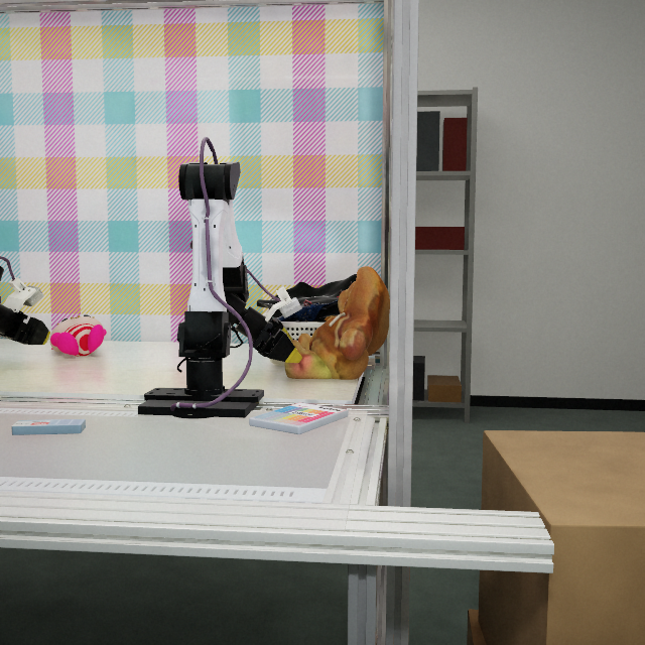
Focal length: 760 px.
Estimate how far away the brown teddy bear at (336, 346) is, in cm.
158.4
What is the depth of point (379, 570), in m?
2.019
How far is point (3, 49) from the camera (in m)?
2.106
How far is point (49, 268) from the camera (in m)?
2.162
